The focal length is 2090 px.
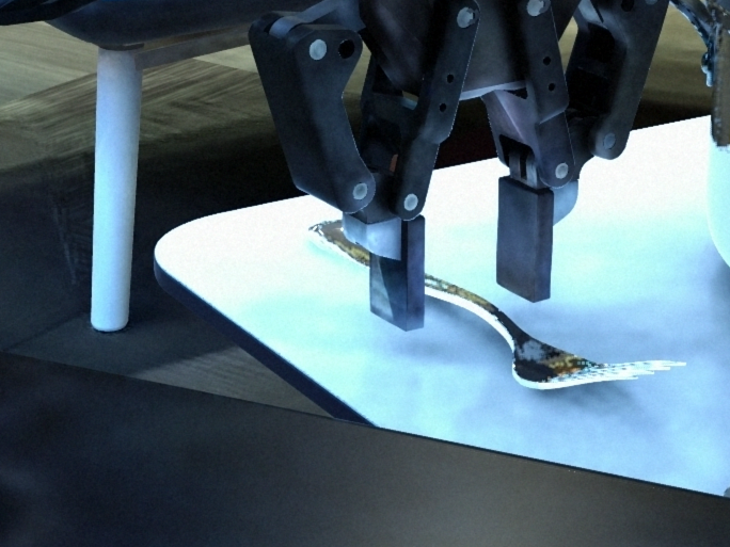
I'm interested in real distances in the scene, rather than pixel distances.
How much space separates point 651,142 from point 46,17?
0.321 meters

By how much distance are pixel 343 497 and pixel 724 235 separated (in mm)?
411

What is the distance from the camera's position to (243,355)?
2.145m

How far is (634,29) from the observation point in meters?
0.652

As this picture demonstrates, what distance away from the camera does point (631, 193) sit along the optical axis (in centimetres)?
78.6

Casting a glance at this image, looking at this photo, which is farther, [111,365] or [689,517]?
[111,365]

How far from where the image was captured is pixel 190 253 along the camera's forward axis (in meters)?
0.732

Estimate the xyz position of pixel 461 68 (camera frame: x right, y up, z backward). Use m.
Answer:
(0.028, 0.060, -0.615)

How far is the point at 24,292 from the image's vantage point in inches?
90.27

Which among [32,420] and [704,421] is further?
[704,421]

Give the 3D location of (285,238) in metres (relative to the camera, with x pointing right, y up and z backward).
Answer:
(-0.028, 0.013, -0.745)

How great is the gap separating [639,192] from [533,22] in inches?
6.97

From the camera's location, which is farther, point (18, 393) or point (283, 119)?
point (283, 119)

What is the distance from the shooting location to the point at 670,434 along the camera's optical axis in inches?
23.80

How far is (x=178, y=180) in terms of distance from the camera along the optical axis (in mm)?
2631

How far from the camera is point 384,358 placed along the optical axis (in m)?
0.652

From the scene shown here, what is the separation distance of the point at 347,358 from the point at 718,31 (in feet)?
0.527

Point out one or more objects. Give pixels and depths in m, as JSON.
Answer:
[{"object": "fork", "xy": [552, 371], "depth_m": 0.637}]
